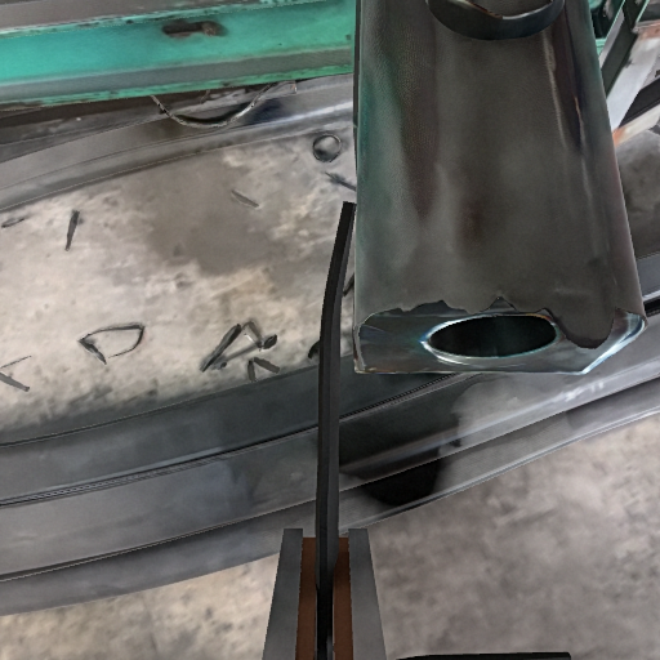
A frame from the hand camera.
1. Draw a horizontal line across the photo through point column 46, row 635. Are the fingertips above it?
Yes.
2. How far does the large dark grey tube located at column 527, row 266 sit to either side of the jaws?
From here, 8.3cm right.
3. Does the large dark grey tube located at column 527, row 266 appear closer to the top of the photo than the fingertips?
Yes.
